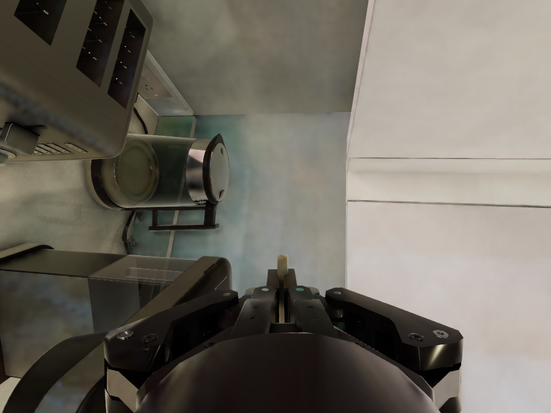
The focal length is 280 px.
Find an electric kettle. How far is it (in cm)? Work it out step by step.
Position in the image: (159, 187)
Edge pixels: (160, 135), (160, 230)
Size in pixels = 230 − 135 = 95 px
Real size ≈ 20.4 cm
Depth = focal length × real size ÷ size in pixels = 280 × 20.4 ÷ 95 = 60.1 cm
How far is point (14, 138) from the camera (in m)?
0.295
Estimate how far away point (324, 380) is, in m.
0.043
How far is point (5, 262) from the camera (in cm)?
38.7
